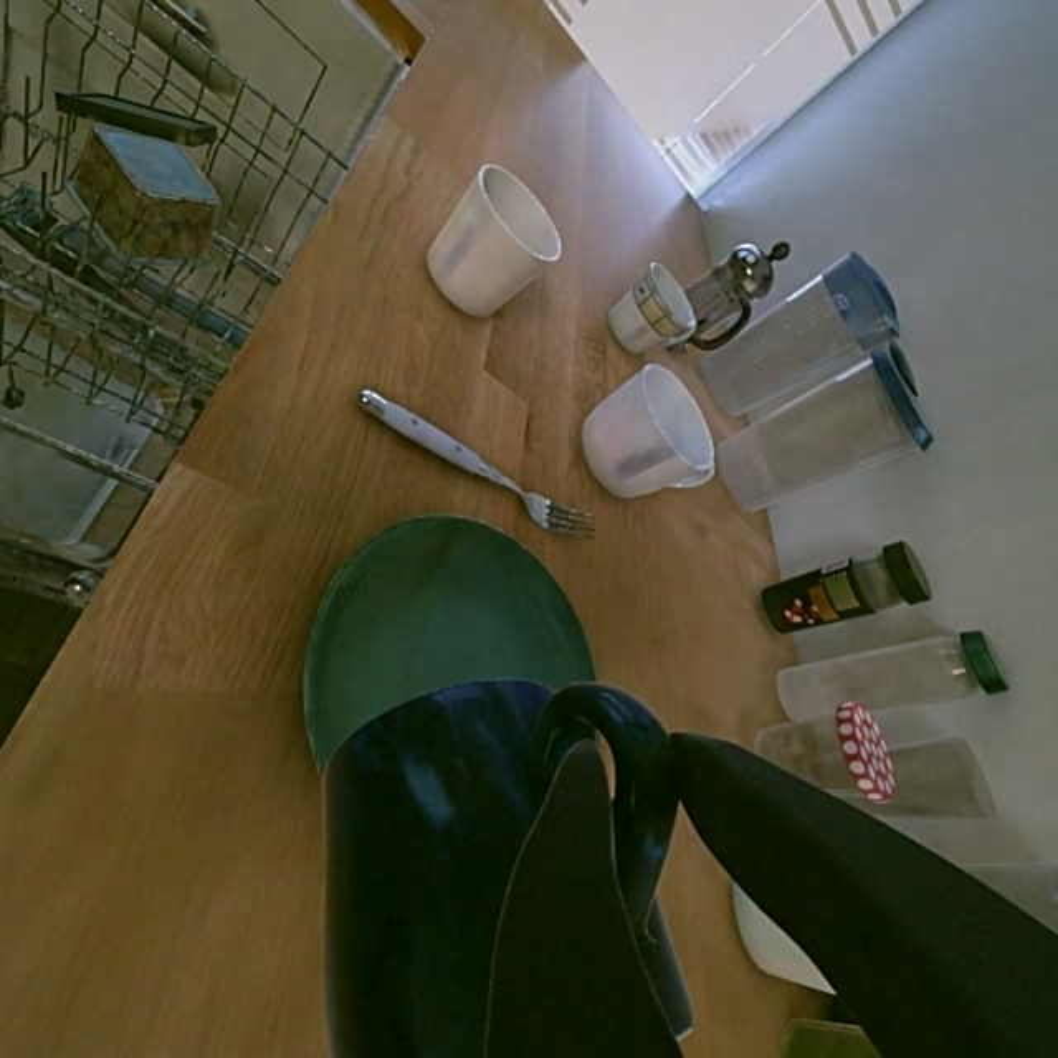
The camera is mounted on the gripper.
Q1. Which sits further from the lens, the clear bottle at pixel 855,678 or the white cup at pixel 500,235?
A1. the clear bottle

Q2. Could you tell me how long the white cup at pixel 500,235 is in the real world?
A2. 10.9 centimeters

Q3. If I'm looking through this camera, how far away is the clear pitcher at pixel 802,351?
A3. 72.6 centimeters

